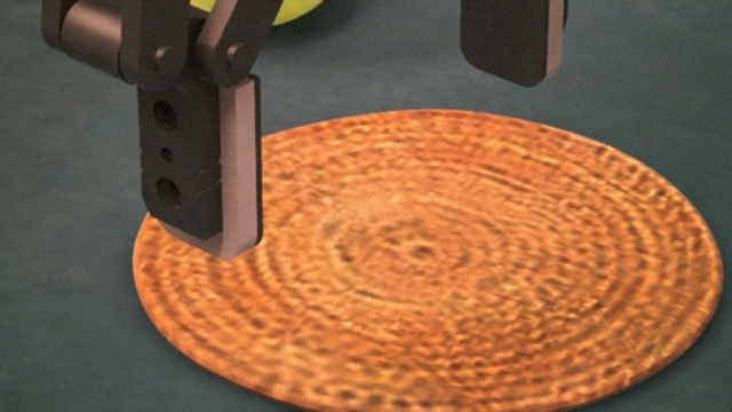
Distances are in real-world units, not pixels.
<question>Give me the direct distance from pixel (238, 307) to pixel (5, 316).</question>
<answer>about 60 millimetres</answer>
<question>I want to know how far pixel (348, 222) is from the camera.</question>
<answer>about 728 millimetres</answer>
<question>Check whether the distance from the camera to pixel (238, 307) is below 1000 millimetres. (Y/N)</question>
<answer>Y</answer>
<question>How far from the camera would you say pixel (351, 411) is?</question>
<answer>about 654 millimetres</answer>
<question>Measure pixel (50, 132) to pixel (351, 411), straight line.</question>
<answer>about 170 millimetres</answer>
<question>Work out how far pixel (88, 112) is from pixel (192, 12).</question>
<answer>about 313 millimetres</answer>
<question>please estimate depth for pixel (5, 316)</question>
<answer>about 696 millimetres</answer>
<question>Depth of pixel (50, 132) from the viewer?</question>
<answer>about 781 millimetres</answer>
